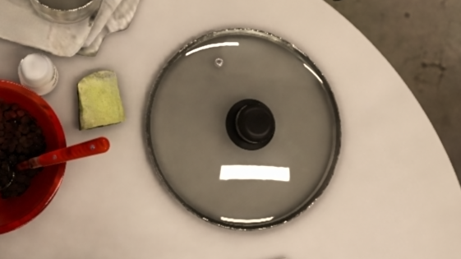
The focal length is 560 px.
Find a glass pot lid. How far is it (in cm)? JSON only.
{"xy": [244, 108], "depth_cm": 64.7}
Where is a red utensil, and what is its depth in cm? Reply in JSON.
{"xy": [74, 154], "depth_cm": 58.9}
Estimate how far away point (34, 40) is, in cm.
67.9
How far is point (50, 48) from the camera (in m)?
0.679
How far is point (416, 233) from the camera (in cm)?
69.9
